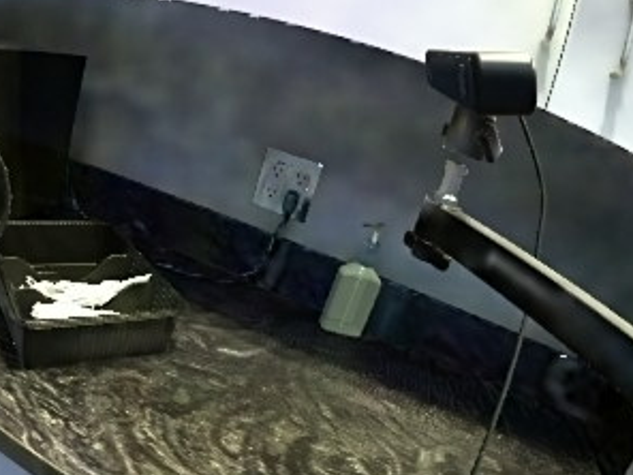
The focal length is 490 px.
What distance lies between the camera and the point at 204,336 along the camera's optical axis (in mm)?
713

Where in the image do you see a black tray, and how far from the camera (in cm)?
(58, 249), 74.0 cm

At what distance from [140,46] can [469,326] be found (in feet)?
2.764

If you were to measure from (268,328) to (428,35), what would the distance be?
20.54 inches

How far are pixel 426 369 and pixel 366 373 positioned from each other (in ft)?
0.471

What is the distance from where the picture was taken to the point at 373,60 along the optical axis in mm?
822

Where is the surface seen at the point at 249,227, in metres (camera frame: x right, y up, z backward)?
(-0.127, 0.018, -0.923)

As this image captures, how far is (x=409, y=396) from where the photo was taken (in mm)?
745

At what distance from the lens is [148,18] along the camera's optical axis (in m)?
0.889

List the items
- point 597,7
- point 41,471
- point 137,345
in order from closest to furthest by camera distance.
point 41,471 → point 597,7 → point 137,345

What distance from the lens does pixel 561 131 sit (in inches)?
30.51

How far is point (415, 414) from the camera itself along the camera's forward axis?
704 millimetres

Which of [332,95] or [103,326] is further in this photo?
[332,95]

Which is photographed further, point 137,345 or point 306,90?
point 306,90

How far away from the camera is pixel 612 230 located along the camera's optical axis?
787mm

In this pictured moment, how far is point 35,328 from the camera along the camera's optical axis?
0.466 meters

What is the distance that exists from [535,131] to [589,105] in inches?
12.61

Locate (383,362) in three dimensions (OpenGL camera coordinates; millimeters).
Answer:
(119, -213, -824)
